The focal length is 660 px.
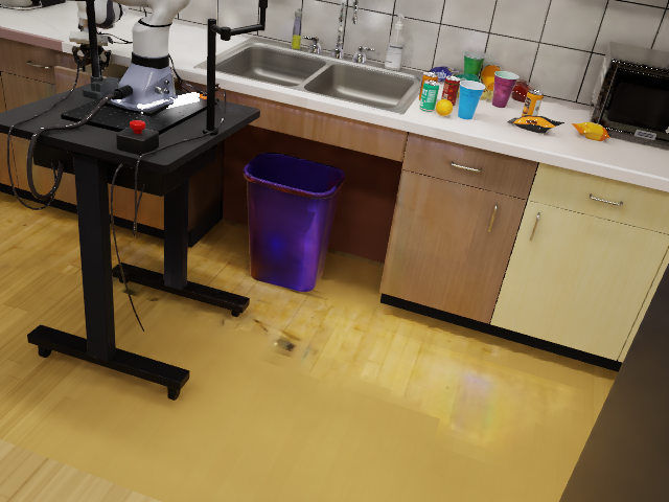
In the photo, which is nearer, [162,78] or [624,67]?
[162,78]

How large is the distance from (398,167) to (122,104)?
4.046 feet

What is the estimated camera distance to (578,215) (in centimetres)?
229.2

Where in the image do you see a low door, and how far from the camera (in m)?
[578, 258], 2.368 m

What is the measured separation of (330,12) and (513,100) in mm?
872

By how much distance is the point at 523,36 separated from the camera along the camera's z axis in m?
2.632

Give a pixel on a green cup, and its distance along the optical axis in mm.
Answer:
(473,58), 2645 mm

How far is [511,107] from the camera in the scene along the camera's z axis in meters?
2.551

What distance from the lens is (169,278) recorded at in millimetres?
2624

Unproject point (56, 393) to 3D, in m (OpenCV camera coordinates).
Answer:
(-0.928, 0.477, 2.205)

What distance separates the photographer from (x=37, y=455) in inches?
78.38

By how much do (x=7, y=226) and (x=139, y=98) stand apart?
53.51 inches

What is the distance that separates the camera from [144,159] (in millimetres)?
1778

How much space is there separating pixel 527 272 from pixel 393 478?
0.916 meters

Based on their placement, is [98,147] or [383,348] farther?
[383,348]

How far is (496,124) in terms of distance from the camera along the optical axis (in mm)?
2363

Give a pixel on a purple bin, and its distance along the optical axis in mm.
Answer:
(283, 249), 2740 mm

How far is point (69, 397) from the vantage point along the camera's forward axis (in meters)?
2.196

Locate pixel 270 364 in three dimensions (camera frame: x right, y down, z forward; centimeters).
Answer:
(-23.8, 42.0, 244.1)

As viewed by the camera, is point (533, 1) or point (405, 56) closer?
point (533, 1)
